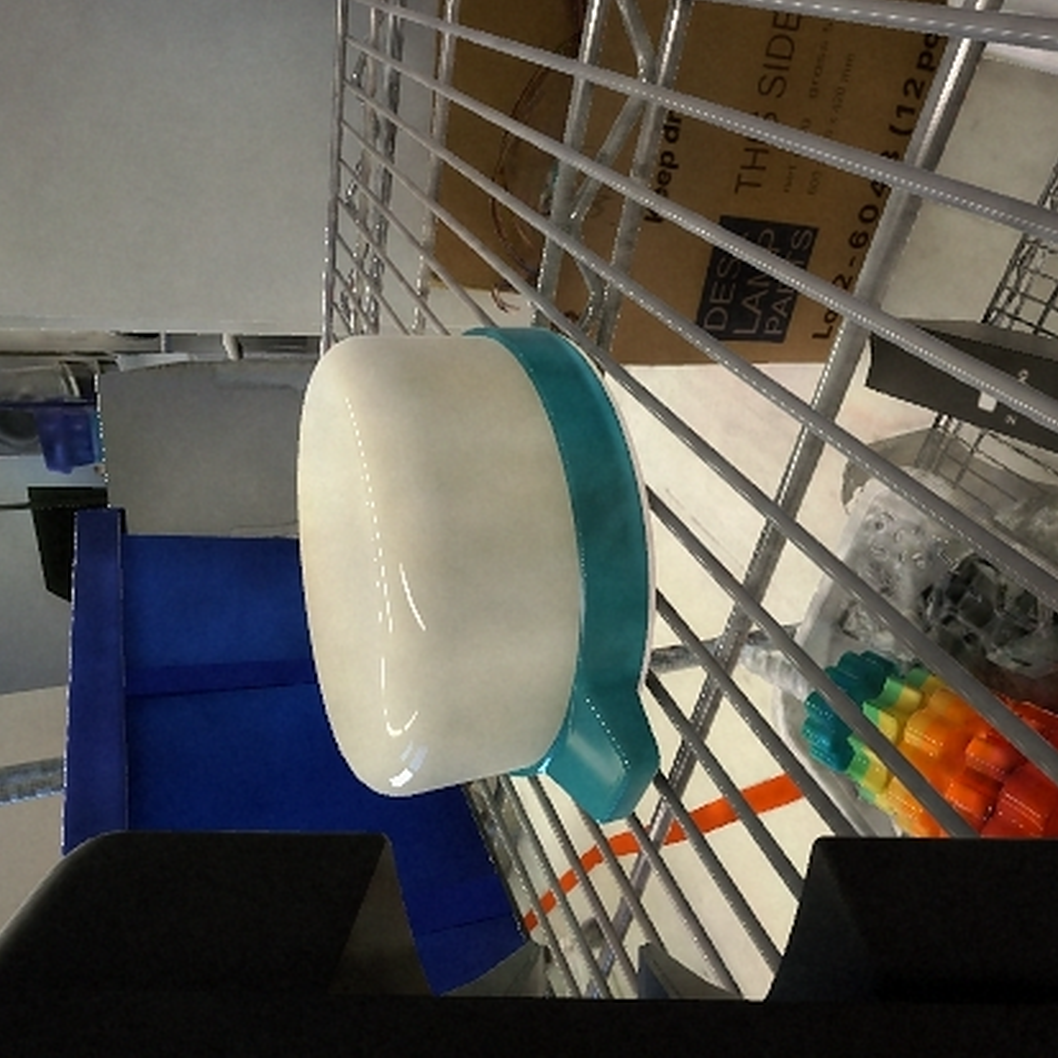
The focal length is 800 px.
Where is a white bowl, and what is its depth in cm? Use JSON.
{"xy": [436, 552], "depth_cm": 16.3}
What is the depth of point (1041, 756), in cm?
10.6
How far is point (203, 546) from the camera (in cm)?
39.8
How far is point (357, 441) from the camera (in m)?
0.175
